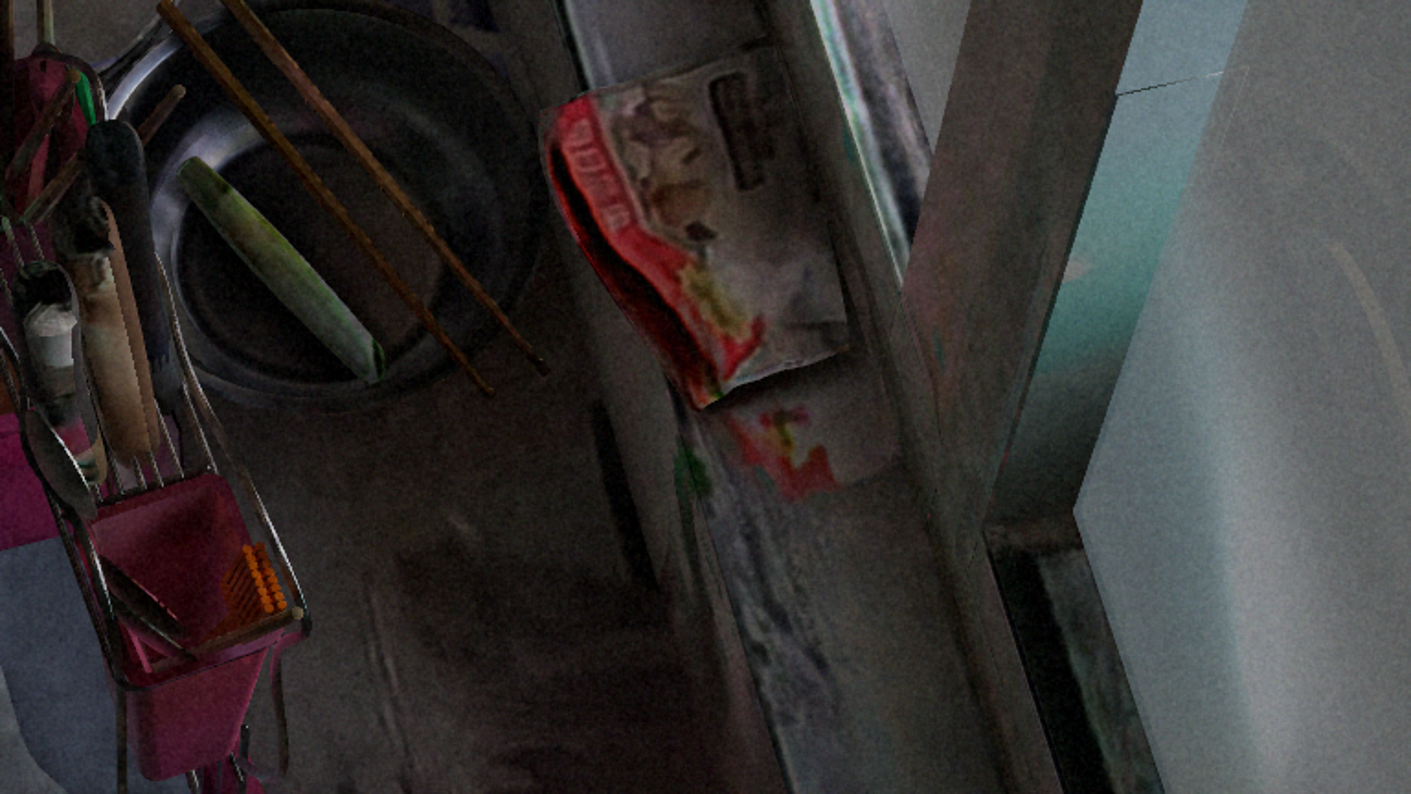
1. Which one is more in the foreground, the spoon at pixel column 57, row 476 or the chopstick at pixel column 309, row 90? Answer in JSON.
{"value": "spoon"}
2. Tell me the distance from the camera to the green onion stalk at pixel column 230, row 221. Measure in m. A rough figure will do. Answer in JSON.
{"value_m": 2.3}
3. Please work out how wide the packet at pixel column 688, row 239 is. Measure in m. A rough figure will do. Answer in JSON.
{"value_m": 0.1}
